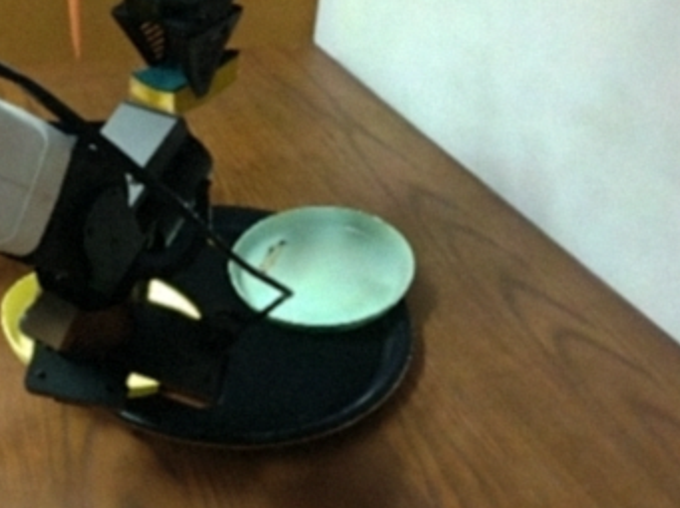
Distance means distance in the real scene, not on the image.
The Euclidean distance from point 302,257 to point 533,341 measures twenty-five centimetres.
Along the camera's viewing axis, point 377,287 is seventy-nine centimetres out.
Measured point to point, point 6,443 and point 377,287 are thirty-nine centimetres apart.
